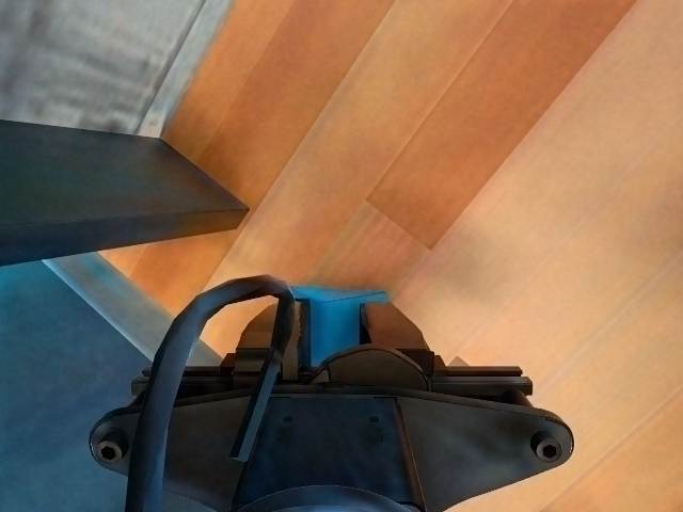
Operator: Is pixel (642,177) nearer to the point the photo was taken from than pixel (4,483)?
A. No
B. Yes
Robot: B
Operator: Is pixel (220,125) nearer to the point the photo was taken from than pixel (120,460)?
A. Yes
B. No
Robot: B
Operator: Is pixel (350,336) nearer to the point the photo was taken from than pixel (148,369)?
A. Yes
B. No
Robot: B
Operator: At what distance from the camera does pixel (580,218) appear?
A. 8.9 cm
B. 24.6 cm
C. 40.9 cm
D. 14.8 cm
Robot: D
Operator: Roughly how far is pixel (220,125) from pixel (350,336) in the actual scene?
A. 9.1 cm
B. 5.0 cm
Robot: A
